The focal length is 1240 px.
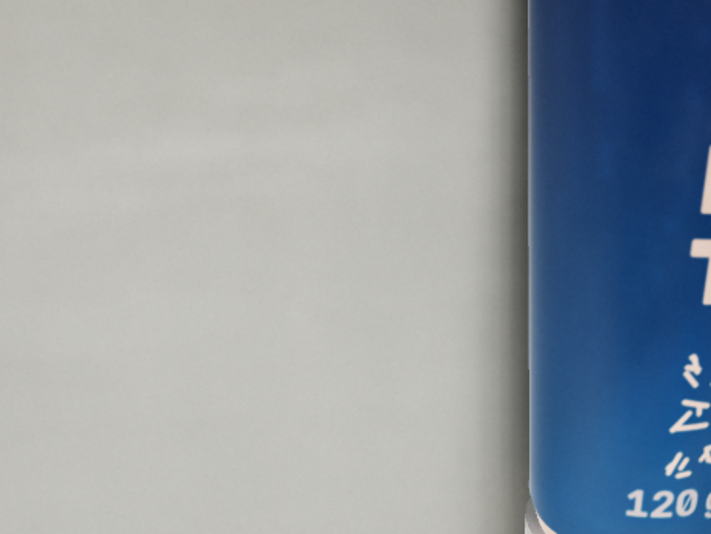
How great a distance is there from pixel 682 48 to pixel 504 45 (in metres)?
0.032

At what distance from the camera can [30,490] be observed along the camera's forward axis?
0.187 meters

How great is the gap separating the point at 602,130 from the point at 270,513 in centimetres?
8.1

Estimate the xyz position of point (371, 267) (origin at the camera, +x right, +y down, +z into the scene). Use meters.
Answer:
(0.003, 0.000, 0.187)

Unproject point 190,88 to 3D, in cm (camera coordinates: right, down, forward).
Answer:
(-2.2, -2.4, 17.1)

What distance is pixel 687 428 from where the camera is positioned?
0.554 feet

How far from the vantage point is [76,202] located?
0.174m

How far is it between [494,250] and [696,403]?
1.59 inches

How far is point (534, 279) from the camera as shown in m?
0.178

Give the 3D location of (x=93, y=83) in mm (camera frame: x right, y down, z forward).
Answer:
(-34, -24, 169)

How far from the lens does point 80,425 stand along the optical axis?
18.5cm

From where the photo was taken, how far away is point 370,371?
0.193 metres

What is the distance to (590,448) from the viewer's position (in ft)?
0.572

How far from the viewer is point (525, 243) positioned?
0.191m

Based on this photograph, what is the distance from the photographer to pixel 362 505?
0.201 meters
